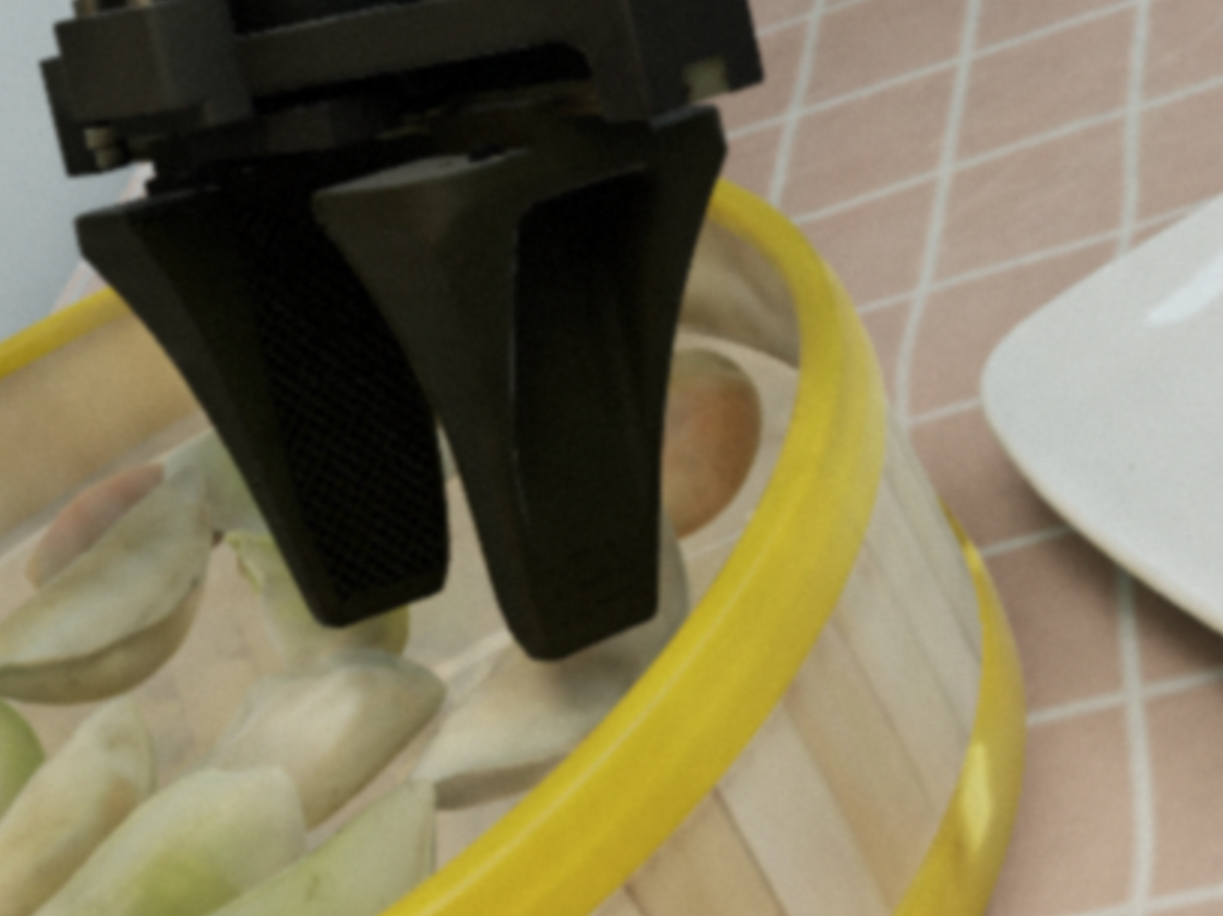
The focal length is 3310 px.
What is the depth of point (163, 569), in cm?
56.9
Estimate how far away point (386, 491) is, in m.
0.495
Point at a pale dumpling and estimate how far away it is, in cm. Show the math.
Position in the image: (160, 584)
Edge pixels: (68, 568), (158, 672)
Span in the image = sqrt((158 - 68)^2 + (672 - 568)^2) = 138 px
Physical span: about 2.4 cm
Depth = focal length * physical span / span in the image = 3310 * 2.4 / 138 = 57.6 cm
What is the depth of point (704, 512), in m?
0.518
